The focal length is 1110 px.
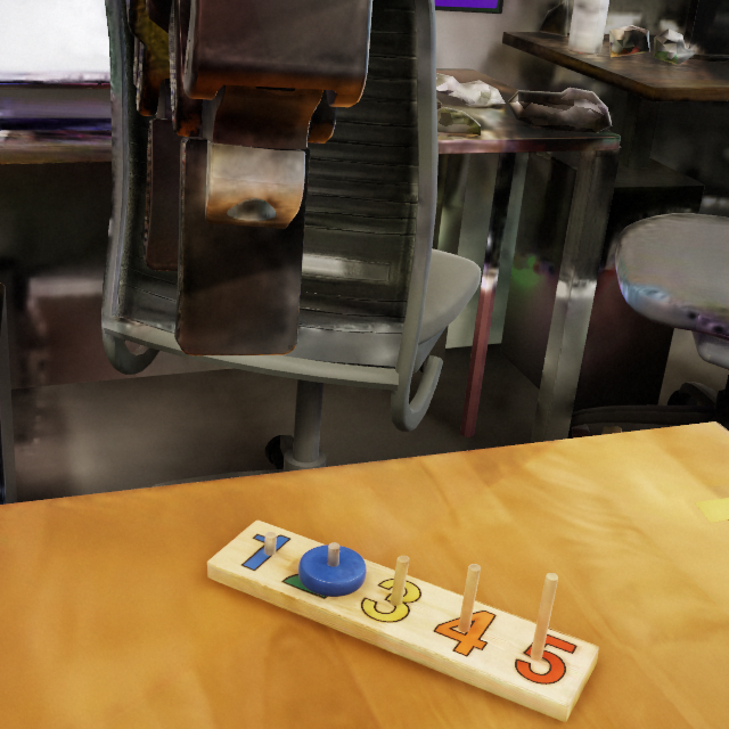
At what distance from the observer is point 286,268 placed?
0.200m

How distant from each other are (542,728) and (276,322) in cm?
41.0

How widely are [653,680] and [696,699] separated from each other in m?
0.024

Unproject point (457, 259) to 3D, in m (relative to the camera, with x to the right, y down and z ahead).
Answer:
(0.161, -0.183, 1.936)

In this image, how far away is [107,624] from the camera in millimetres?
596

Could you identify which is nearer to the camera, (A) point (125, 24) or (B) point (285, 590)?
(B) point (285, 590)

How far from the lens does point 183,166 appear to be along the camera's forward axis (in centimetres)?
19.2

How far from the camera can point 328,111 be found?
0.189 meters

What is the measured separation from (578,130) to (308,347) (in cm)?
76.7

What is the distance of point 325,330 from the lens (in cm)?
157.4

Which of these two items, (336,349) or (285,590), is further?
(336,349)

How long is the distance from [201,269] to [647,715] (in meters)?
0.452

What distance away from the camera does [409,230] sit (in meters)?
1.532

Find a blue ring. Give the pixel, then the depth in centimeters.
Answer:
[342,580], 61.1 centimeters

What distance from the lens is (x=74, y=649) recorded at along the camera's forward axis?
1.888 feet

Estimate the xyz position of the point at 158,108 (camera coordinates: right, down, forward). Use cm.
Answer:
(-5.3, -6.6, 28.7)

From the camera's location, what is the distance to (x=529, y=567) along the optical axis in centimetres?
67.5

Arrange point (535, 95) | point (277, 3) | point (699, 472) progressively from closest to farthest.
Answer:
point (277, 3) < point (699, 472) < point (535, 95)

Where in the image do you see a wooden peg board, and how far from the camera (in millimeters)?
(531,669), 572 millimeters
